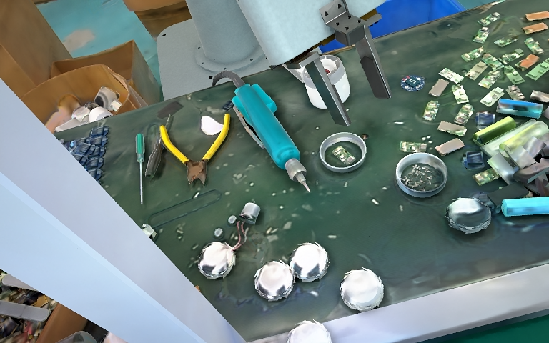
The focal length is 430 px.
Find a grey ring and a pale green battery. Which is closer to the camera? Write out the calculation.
Grey ring: pixel (344, 136), depth ≈ 57.1 cm
Pale green battery: pixel (517, 141), depth ≈ 49.4 cm
Depths: 49.4 < 57.1
Closer to the camera: pale green battery
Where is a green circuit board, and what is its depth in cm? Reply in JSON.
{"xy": [344, 153], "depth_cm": 55.9}
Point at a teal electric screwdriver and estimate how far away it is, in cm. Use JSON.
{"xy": [269, 127], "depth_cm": 56.8}
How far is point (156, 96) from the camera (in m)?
1.834
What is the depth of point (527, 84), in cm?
56.7
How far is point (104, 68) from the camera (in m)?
1.208
